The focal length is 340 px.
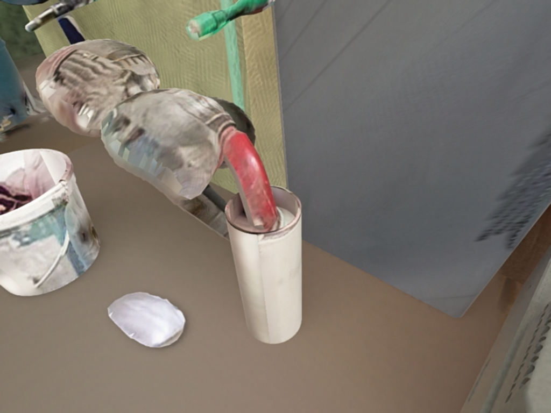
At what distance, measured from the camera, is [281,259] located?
50.8 cm

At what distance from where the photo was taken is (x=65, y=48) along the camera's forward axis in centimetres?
63.4

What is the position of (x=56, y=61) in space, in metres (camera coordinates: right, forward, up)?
(-0.394, 0.607, 0.261)

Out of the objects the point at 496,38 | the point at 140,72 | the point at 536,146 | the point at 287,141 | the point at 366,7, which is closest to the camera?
the point at 496,38

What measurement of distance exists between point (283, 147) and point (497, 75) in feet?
1.314

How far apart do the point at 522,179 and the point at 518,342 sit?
0.682 feet

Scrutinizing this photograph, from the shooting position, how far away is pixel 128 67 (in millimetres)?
544

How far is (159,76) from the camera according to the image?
1.895ft

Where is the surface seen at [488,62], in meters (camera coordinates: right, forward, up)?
(0.253, 0.401, 0.172)

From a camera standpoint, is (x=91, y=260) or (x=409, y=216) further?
(x=91, y=260)

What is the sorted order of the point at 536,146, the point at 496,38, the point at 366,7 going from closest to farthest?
the point at 496,38
the point at 536,146
the point at 366,7

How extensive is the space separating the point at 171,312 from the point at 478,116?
628mm

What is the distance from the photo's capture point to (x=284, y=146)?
2.334 ft

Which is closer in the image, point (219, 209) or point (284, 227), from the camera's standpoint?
point (284, 227)

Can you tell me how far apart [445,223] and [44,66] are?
773mm

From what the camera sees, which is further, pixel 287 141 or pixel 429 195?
pixel 287 141

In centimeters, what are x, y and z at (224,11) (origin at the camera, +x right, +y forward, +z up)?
(-7.5, 49.2, 28.5)

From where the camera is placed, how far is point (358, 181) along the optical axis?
0.635 m

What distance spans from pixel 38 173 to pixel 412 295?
36.81 inches

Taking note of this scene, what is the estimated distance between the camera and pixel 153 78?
0.555 meters

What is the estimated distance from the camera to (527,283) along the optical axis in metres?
0.608

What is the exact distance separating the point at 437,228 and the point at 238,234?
0.347 meters

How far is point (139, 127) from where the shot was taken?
460 millimetres
